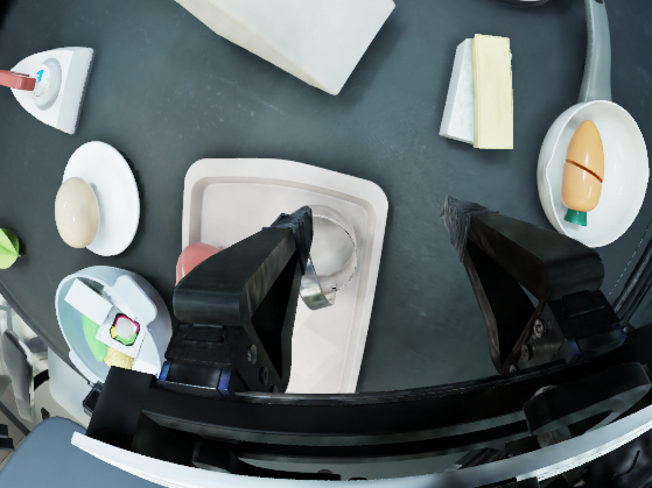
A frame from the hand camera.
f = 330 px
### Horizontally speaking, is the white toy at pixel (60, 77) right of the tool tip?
Nope

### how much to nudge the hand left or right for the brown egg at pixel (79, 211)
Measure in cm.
23 cm left

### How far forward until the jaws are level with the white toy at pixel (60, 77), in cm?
10 cm

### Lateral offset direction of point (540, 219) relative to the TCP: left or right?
Right

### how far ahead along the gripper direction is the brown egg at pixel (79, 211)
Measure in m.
0.04 m

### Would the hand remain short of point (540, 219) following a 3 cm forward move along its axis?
Yep

